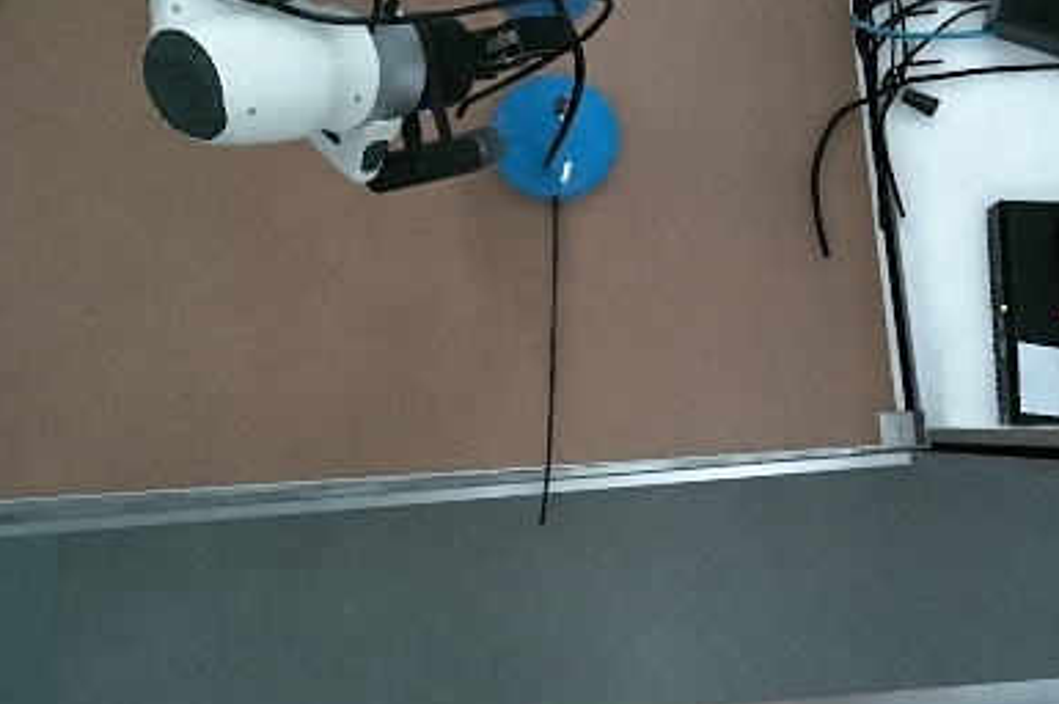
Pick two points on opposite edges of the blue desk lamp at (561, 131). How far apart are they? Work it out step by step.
True size ~ 14.8 cm
Edge pixels: (499, 173), (607, 102)
Apparent size = sqrt((607 - 499)**2 + (173 - 102)**2) = 129 px
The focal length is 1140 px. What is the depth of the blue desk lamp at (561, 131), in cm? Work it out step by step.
Depth = focal length * true size / apparent size = 1140 * 14.8 / 129 = 130.8 cm
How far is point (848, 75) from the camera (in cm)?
132.2
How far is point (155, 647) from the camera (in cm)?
191.0
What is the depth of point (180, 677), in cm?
190.0
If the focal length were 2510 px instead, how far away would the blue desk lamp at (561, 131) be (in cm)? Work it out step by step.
Depth = focal length * true size / apparent size = 2510 * 14.8 / 129 = 288.0 cm
